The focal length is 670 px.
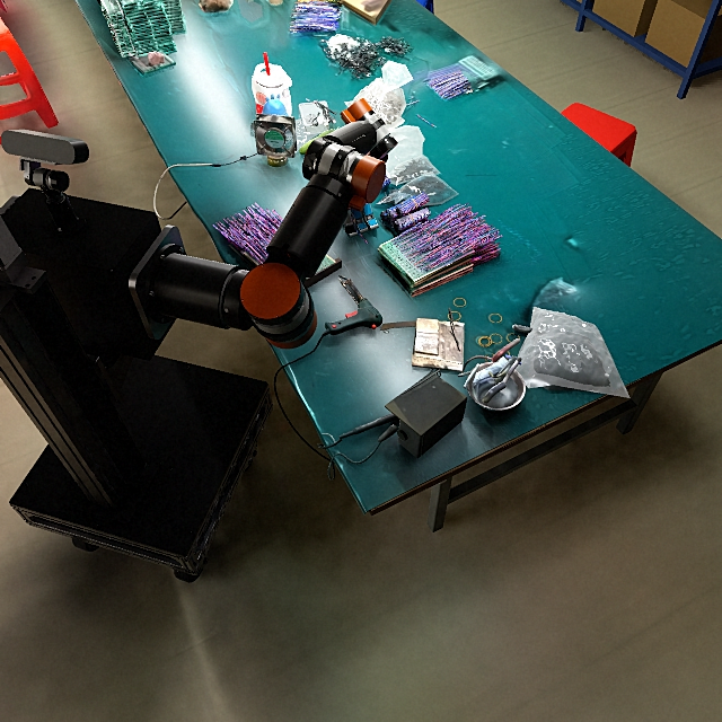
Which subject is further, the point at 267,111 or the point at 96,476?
the point at 267,111

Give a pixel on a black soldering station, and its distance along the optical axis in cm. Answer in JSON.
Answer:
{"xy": [432, 403], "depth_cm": 143.4}

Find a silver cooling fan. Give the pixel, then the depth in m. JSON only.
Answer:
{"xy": [267, 133], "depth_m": 2.039}

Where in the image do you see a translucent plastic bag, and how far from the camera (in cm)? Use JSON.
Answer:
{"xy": [562, 363], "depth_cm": 153.6}

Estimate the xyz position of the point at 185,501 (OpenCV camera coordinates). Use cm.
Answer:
(-46.1, 36.9, 177.5)

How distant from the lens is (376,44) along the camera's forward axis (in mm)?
2561

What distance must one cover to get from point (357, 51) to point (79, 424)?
1751 mm

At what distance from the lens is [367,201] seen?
1.347 meters

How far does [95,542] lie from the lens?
5.971 ft

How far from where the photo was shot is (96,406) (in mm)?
1498

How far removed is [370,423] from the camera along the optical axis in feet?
4.917

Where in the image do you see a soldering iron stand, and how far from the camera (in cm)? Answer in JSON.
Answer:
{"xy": [454, 352], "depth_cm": 163.3}

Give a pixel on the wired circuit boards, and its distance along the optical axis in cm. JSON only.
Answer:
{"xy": [436, 249], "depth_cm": 179.7}

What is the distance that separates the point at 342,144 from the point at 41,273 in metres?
0.641

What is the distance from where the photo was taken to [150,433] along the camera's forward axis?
6.256 ft

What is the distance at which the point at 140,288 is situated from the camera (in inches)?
52.33

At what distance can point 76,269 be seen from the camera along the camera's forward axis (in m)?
1.322

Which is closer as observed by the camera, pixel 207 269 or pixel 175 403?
pixel 207 269

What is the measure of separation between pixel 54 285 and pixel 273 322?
0.484 metres

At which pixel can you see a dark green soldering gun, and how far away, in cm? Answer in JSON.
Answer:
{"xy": [368, 317], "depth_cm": 167.4}

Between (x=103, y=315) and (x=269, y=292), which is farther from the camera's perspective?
(x=103, y=315)

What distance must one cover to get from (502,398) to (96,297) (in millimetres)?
889

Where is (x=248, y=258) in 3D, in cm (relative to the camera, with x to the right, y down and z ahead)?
(-30.4, -27.7, 182.8)
